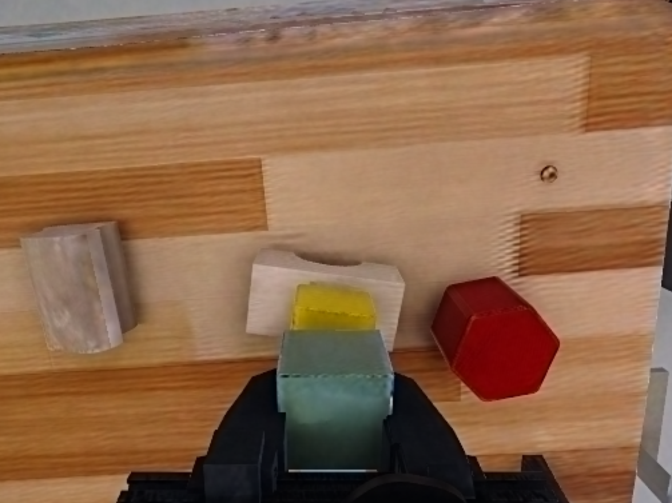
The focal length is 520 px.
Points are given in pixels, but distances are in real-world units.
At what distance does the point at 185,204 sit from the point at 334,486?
14.4 cm

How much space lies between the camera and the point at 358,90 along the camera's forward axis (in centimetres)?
21.7

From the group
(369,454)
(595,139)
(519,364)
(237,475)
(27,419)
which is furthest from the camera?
(27,419)

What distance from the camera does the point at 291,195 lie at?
0.23 m

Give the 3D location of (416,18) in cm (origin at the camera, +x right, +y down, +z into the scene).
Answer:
(3.1, -9.1, 21.2)

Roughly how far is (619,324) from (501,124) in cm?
10.8

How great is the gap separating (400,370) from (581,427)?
0.10m

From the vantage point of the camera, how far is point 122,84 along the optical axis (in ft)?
0.70

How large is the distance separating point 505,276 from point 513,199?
34 millimetres

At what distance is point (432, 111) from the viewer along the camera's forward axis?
220mm

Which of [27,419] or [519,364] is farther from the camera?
[27,419]

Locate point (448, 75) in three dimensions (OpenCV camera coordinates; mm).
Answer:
(45, -70, 217)

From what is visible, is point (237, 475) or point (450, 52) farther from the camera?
point (450, 52)

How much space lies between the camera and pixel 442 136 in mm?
222

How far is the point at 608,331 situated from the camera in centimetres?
24.4

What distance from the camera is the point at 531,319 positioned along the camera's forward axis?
0.20 meters

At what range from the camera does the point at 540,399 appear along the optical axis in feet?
0.82
